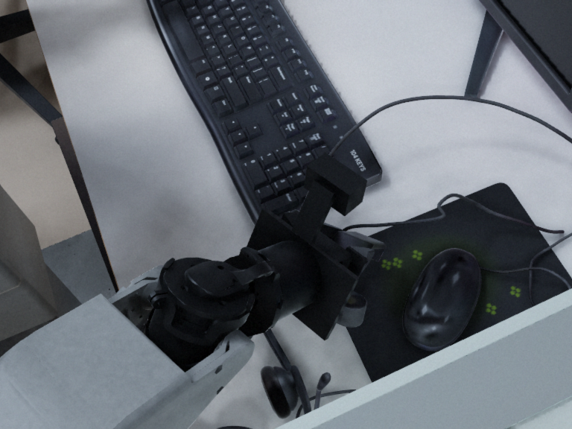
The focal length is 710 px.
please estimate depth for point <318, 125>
About 804 mm
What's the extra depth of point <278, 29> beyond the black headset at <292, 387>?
About 241 mm
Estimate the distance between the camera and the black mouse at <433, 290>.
About 671 mm
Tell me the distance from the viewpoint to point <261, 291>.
About 529 mm
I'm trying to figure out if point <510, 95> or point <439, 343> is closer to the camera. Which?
Point <439, 343>
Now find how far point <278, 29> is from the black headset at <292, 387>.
About 453 mm
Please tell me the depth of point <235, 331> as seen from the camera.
About 478 mm
